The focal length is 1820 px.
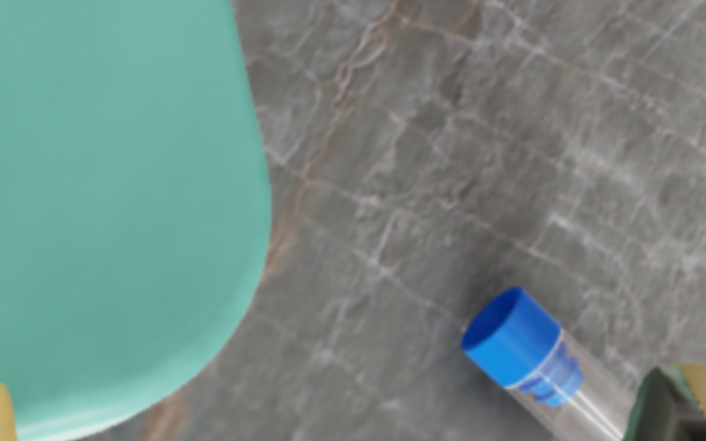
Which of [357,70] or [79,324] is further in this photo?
[357,70]

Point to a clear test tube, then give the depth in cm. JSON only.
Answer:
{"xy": [565, 407], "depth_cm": 31.8}

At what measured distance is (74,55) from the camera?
0.156 metres

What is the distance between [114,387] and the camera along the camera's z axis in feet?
0.513

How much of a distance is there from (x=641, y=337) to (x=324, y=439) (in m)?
0.063

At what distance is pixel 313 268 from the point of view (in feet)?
1.052

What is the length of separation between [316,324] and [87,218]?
166mm

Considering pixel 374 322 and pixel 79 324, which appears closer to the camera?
pixel 79 324

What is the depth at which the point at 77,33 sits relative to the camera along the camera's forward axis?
0.157 meters

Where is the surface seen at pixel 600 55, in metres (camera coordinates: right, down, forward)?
(0.046, -0.031, 0.339)

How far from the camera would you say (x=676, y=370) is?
0.102 m

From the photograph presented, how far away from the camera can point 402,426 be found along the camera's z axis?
0.324 m

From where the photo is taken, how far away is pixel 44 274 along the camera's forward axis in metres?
0.155

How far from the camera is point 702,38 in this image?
34.5 cm

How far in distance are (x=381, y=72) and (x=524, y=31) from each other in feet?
0.094

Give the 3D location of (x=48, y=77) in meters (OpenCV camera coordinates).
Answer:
(-0.026, -0.012, 0.156)

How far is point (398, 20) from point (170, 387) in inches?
6.97
